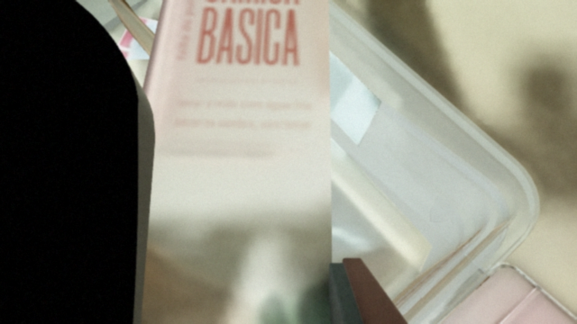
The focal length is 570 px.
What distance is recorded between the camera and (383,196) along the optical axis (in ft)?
1.179

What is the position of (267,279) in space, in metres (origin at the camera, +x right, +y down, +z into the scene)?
(-0.005, 0.026, 0.127)

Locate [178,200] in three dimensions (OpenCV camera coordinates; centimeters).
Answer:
(-2.6, 0.9, 13.8)

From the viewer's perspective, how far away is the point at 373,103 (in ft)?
1.129

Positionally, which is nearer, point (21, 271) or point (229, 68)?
point (21, 271)

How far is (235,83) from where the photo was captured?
158mm

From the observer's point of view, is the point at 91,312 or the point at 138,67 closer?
the point at 91,312

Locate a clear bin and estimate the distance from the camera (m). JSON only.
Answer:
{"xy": [398, 304], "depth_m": 0.279}

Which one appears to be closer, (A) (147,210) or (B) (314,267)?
(A) (147,210)

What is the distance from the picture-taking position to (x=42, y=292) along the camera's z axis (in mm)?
19

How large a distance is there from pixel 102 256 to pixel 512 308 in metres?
0.386

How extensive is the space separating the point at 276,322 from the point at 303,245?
1.9 cm

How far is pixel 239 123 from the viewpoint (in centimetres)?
15.1

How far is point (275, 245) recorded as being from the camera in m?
0.132

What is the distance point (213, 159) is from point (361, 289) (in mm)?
56

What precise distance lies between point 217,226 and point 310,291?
2.7 cm

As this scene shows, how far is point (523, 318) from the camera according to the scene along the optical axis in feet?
1.181

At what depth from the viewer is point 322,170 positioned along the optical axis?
143mm
